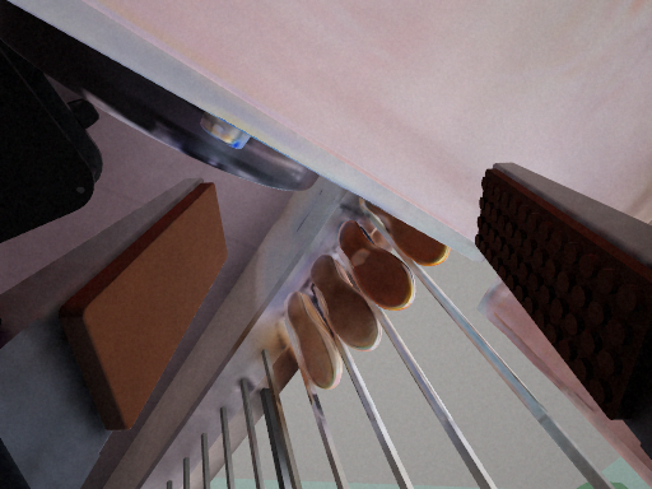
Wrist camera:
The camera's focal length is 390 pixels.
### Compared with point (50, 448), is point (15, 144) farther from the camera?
yes

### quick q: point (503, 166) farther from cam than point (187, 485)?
no

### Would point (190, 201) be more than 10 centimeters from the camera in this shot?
no

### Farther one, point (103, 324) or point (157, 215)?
point (157, 215)

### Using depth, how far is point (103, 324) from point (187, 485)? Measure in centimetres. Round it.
139 centimeters

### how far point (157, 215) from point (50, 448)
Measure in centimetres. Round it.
4 centimeters

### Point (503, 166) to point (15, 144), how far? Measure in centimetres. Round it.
78 centimeters

